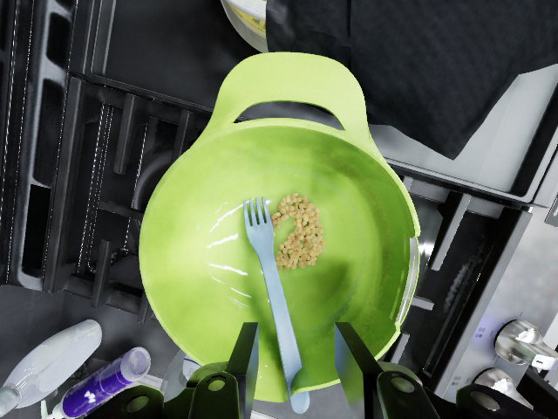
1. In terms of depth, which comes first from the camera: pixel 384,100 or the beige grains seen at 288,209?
pixel 384,100
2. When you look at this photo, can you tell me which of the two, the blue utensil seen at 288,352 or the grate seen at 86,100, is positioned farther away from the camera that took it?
grate
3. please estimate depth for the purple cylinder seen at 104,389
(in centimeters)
33.9
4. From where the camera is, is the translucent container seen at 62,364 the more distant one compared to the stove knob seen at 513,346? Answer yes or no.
yes
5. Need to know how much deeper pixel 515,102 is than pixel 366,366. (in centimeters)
12.9
